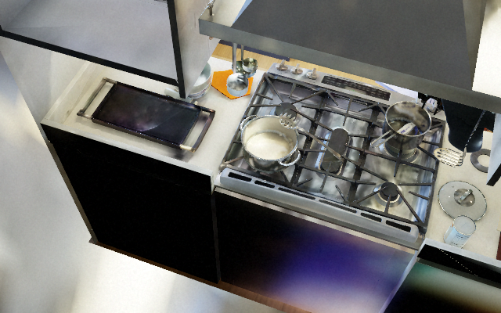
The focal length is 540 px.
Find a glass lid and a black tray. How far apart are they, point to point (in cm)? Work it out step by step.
Glass lid: at (449, 198), depth ≈ 195.1 cm
Black tray: at (156, 121), depth ≈ 213.5 cm
Difference across the image ≈ 114.1 cm
Depth difference = 213.5 − 195.1 = 18.4 cm
Distance = √(difference across the image² + depth difference²) = √(114.1² + 18.4²) = 115.6 cm
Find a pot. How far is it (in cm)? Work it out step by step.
Position in the image: (399, 111)
Opposite edges: (394, 147), (416, 103)
Span in the image = √((416 − 394)² + (147 − 103)²) = 49 px
Real span ≈ 19.1 cm
Depth = focal length × real span / span in the image = 540 × 19.1 / 49 = 210.5 cm
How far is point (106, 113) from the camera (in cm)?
215.6
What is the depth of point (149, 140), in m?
2.103
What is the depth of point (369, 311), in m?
2.391
